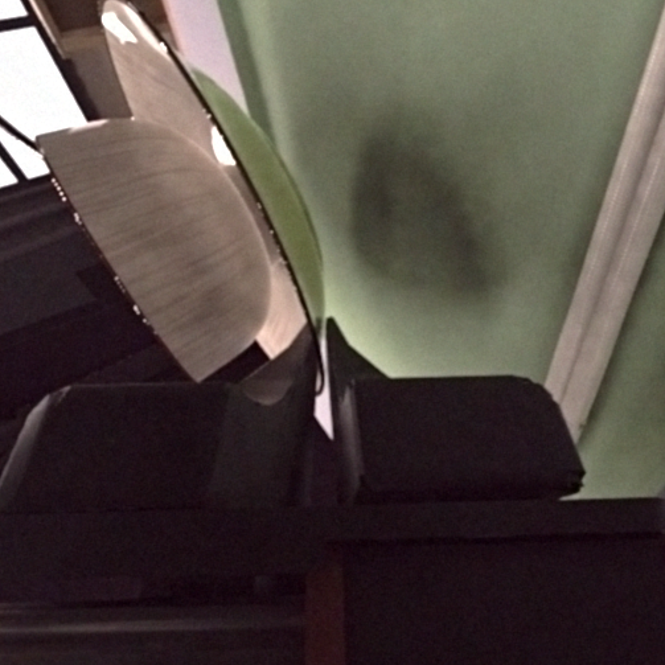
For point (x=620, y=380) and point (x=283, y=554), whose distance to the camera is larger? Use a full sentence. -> Of point (x=620, y=380) and point (x=283, y=554), the more remote from the camera is point (x=620, y=380).
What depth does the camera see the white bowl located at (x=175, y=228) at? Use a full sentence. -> Relative to the camera, the white bowl located at (x=175, y=228) sits at a depth of 11.6 centimeters.
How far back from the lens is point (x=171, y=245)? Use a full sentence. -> Point (x=171, y=245) lies at roughly 11.5 centimeters from the camera.
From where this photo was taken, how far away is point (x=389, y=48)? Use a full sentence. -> From where the picture was taken, point (x=389, y=48) is about 12.5 centimeters away.
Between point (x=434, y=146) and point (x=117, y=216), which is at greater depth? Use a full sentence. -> Of point (x=434, y=146) and point (x=117, y=216), the camera is farther from point (x=434, y=146).
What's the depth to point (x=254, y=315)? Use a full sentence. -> As far as I can tell, point (x=254, y=315) is 14.9 centimeters from the camera.
